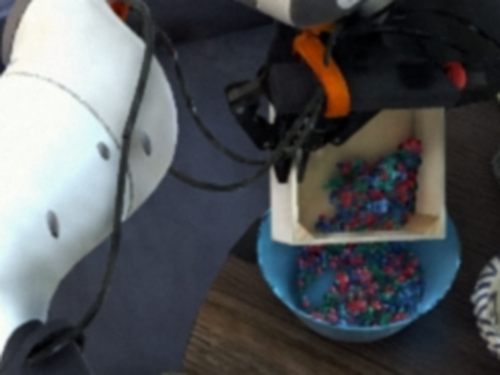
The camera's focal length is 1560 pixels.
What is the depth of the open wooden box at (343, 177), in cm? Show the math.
Actual size ≈ 14.4 cm
Endpoints: (270, 180), (444, 173)
Apparent size = √((444 − 270)² + (180 − 173)²) = 174 px
Depth = focal length × actual size ÷ apparent size = 1560 × 14.4 ÷ 174 = 129.1 cm
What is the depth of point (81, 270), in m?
2.293
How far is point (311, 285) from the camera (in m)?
1.436
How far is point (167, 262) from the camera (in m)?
2.282
